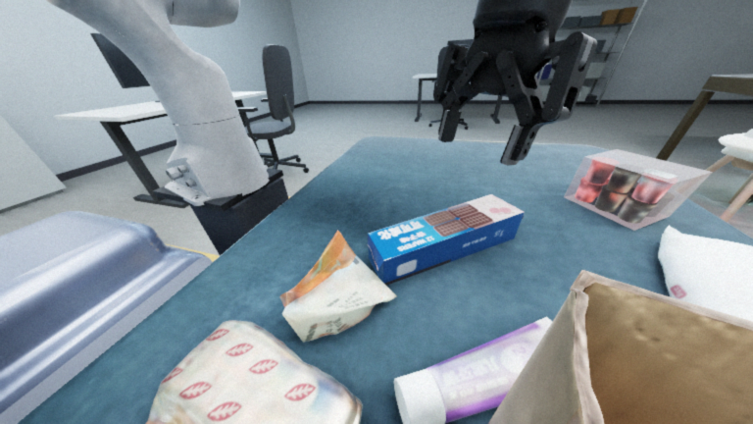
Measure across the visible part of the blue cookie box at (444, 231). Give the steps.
True size: about 6.8 cm
Opposite edges: (438, 211), (454, 260)
Size in the image = sqrt((454 - 438)^2 + (260 - 211)^2) = 52 px
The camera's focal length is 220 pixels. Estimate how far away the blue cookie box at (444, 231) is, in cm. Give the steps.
Depth = focal length * true size / size in the image = 220 * 6.8 / 52 = 28.8 cm
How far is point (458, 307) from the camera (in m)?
0.24
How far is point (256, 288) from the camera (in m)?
0.27
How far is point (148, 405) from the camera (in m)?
0.18
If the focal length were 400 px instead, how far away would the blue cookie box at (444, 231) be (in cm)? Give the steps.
Depth = focal length * true size / size in the image = 400 * 6.8 / 52 = 52.3 cm
